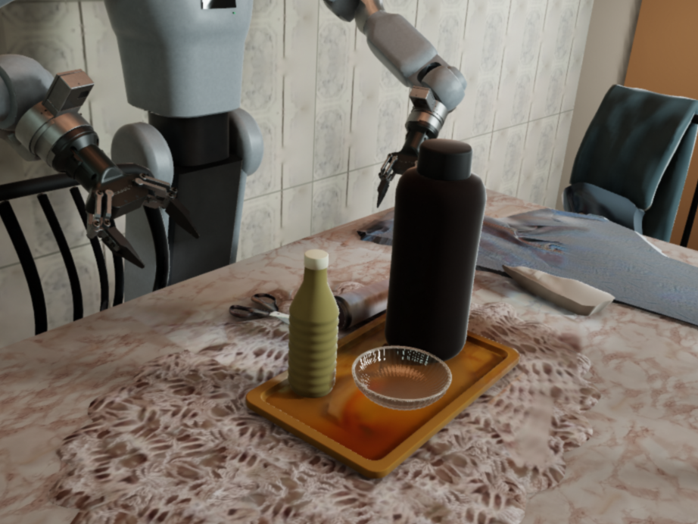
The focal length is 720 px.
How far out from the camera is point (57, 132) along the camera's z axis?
894mm

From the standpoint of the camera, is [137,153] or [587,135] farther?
[587,135]

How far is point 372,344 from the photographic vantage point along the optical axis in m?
1.01

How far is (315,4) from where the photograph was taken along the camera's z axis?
2088 mm

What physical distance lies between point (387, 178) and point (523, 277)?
1.423 ft

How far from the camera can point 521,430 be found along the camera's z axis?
855mm

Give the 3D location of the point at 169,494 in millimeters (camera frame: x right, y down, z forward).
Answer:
(-181, 235, 728)

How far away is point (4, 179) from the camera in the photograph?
1.58 metres

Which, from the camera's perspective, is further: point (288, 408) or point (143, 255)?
point (143, 255)

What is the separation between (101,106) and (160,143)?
0.50 meters

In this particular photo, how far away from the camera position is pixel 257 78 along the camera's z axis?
6.610 ft

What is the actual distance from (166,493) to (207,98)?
0.78 meters

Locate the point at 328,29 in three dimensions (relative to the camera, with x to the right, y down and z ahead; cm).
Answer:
(-6.0, -69.0, 216.1)

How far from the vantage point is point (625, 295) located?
120.0cm

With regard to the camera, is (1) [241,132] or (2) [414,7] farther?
(2) [414,7]

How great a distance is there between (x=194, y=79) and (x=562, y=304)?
0.73 metres

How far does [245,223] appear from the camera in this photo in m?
2.16
